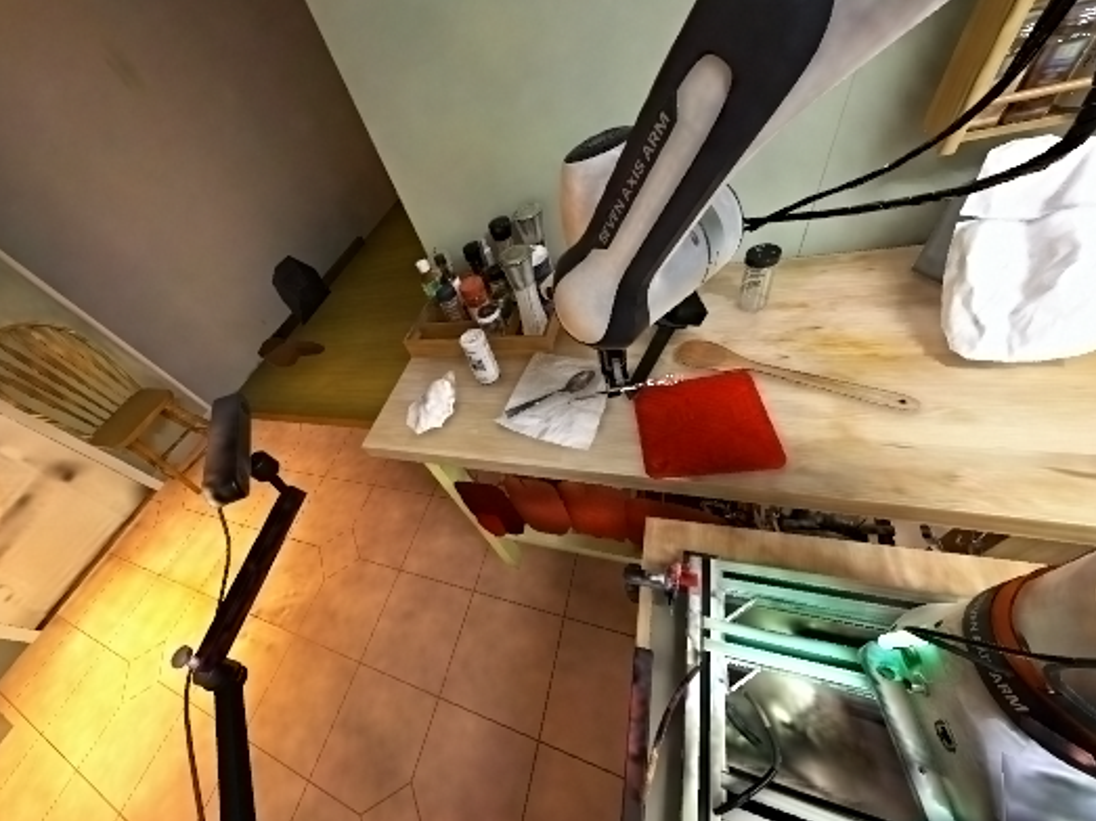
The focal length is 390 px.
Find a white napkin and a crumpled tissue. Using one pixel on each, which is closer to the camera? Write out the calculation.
White napkin: pixel (575, 424), depth ~ 69.3 cm
Crumpled tissue: pixel (420, 415), depth ~ 80.1 cm
Depths: 69.3 < 80.1
Closer: white napkin
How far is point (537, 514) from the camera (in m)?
0.922
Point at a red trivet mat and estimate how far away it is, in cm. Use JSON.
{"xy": [740, 440], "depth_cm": 57.9}
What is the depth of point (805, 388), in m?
0.600
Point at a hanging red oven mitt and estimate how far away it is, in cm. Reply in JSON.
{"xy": [478, 501], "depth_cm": 92.3}
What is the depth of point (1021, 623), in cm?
27.5
